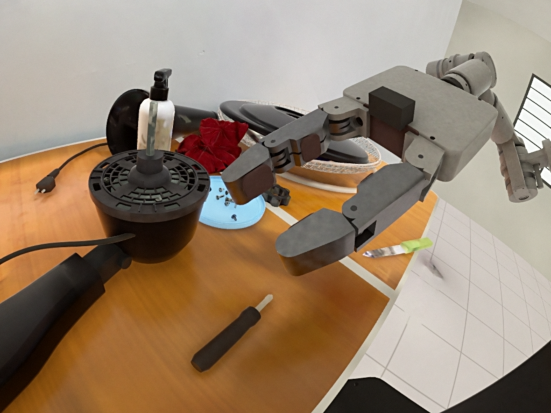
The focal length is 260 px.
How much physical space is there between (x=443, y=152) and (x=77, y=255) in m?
0.340

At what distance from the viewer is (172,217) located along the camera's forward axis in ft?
0.695

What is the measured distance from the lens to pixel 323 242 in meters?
0.169

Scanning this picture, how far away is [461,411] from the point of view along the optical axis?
0.853ft

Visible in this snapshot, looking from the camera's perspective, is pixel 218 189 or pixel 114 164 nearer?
pixel 114 164

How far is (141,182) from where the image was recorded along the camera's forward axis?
0.223 m

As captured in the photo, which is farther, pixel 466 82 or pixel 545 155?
pixel 545 155

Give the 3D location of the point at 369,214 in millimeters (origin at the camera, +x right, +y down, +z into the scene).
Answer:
(65, 6, 172)

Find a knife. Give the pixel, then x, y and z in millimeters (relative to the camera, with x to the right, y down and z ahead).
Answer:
(404, 246), at (222, 69, 410)

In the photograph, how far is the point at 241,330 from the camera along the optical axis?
0.704 ft

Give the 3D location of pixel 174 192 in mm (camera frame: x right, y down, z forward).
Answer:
(-94, -13, 231)

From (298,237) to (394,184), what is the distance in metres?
0.083

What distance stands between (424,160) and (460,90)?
15.3 centimetres

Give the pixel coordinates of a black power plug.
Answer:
(44, 183)

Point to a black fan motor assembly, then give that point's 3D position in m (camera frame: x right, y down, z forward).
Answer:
(128, 204), at (-0.125, -0.002, 0.199)

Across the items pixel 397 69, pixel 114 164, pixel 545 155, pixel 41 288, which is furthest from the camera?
pixel 545 155

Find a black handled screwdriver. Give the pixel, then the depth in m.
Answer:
[220, 349], 0.192 m

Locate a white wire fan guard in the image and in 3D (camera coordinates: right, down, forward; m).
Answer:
(373,145), at (0.272, -0.170, 0.685)

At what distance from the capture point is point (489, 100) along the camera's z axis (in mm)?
357

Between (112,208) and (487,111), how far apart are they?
15.04 inches

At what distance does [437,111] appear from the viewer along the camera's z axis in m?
0.223

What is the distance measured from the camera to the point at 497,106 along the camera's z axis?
1.188 ft
